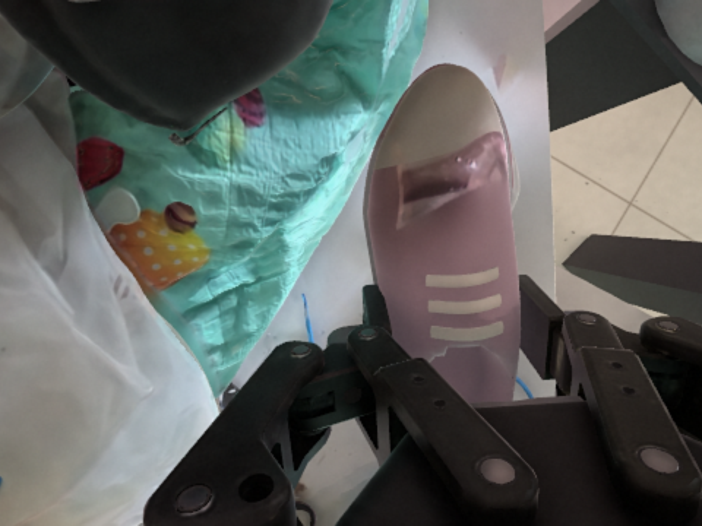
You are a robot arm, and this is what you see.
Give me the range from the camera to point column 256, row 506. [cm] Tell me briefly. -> 7.1 centimeters, roughly.
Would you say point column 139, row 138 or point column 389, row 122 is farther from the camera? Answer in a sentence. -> That would be point column 139, row 138.
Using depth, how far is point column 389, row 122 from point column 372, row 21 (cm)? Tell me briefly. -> About 14.6 centimeters apart.
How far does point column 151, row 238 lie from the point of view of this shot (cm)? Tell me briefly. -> 23.2 centimeters from the camera.
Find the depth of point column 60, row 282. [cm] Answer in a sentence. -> The camera is 20.2 centimeters from point column 60, row 282.
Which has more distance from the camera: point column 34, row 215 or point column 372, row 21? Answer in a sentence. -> The more distant is point column 372, row 21.
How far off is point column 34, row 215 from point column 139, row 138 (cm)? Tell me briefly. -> Around 5.9 centimeters.
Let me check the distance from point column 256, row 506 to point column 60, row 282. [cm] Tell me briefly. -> Best guess: 17.7 centimeters.
